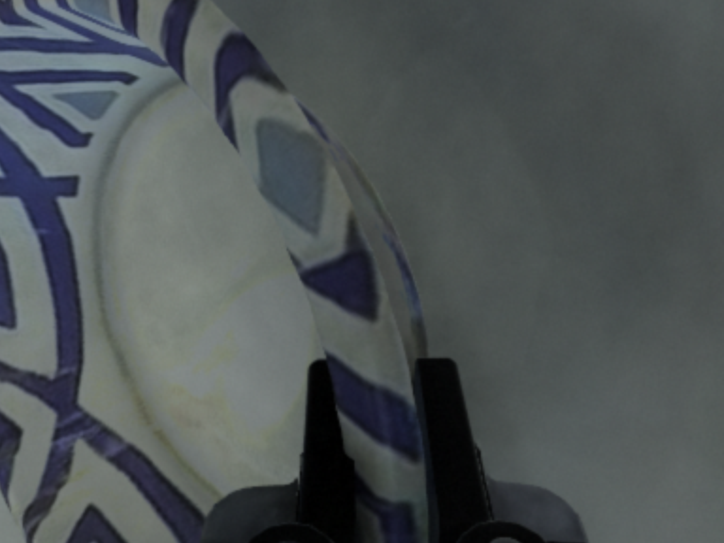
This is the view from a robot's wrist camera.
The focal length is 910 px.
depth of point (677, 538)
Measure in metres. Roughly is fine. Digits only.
0.18
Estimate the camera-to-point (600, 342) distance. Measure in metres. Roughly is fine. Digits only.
0.18
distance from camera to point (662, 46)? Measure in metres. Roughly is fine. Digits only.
0.16
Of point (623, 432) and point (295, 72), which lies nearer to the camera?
point (623, 432)
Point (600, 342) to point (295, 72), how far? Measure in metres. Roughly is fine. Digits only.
0.10
